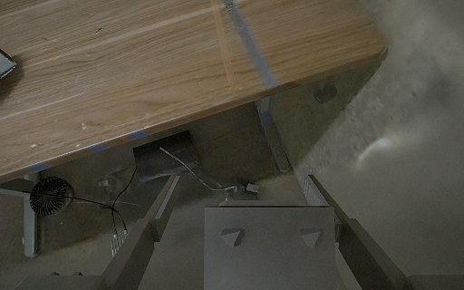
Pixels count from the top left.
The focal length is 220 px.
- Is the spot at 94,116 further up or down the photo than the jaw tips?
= up
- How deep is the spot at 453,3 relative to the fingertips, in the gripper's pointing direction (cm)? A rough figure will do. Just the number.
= 17
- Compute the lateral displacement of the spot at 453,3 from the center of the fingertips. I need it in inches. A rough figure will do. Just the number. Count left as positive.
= -11
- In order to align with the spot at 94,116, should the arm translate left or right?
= left
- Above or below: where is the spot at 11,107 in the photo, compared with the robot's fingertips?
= above
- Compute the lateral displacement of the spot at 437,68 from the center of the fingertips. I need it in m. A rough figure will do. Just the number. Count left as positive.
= -0.29
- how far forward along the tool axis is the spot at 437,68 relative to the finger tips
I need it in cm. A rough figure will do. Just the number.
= 19
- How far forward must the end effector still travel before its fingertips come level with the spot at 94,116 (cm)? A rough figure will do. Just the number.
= 22
